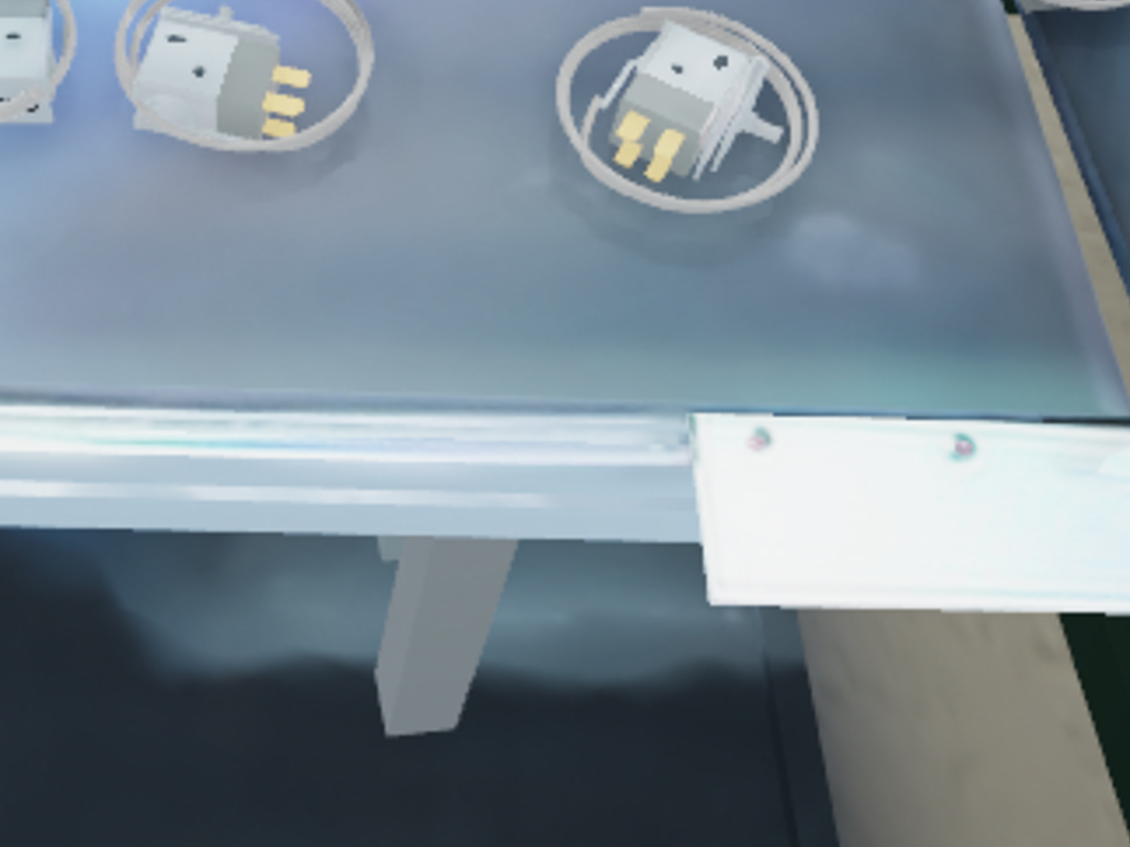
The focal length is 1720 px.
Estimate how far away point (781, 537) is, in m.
0.487
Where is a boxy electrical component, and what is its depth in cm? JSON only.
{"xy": [676, 113], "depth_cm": 55.5}
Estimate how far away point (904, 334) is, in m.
0.539
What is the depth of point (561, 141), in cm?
57.5
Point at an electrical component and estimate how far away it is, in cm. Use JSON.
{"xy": [204, 68], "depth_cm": 55.2}
